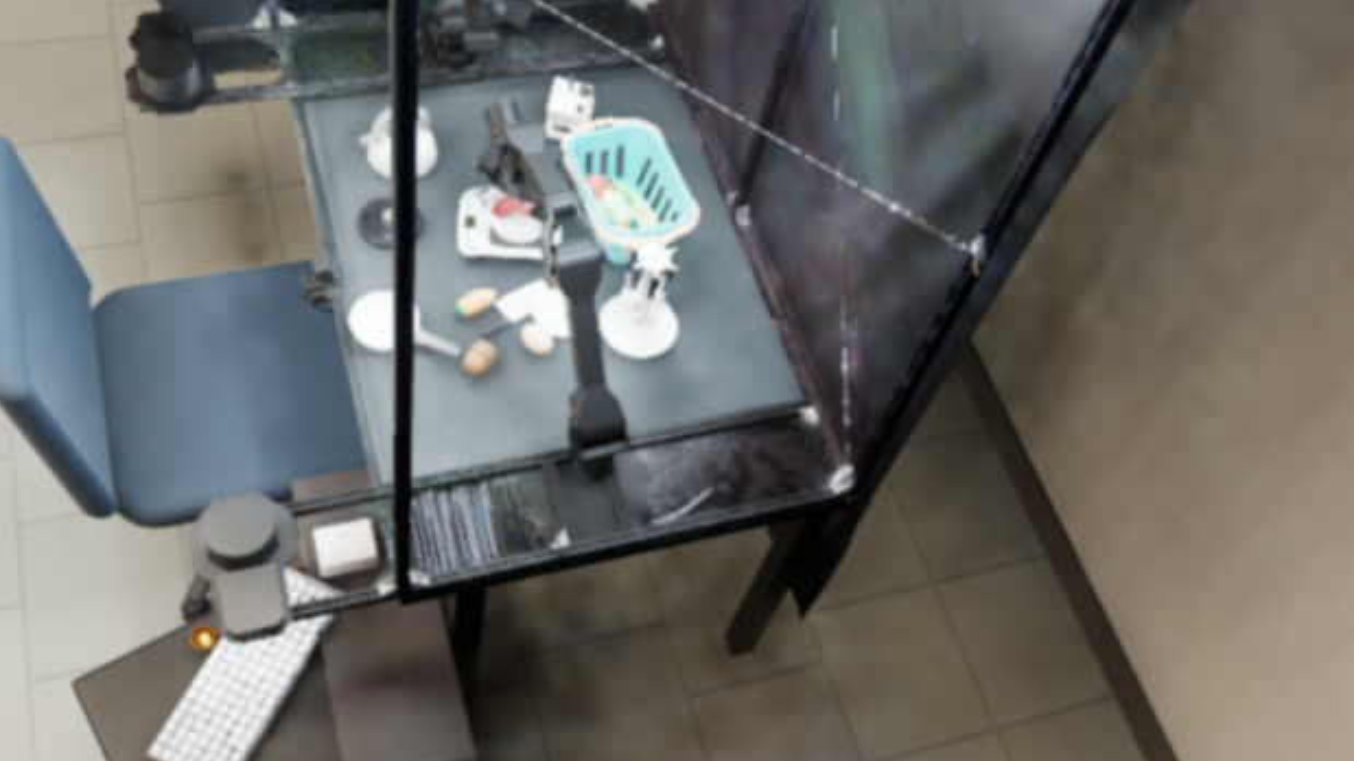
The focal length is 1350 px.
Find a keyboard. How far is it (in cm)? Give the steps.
Pixel: (230, 687)
Edge pixels: (206, 662), (279, 706)
Span in the image = sqrt((279 - 206)^2 + (706 - 662)^2) = 85 px
Physical span ≈ 14.0 cm
Depth = focal length * physical span / span in the image = 1350 * 14.0 / 85 = 222.4 cm
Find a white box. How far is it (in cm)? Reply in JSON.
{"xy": [340, 543], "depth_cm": 228.0}
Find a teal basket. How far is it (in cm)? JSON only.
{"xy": [642, 132], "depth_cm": 245.6}
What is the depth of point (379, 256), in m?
2.365
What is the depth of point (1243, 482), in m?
2.467
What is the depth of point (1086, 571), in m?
3.006
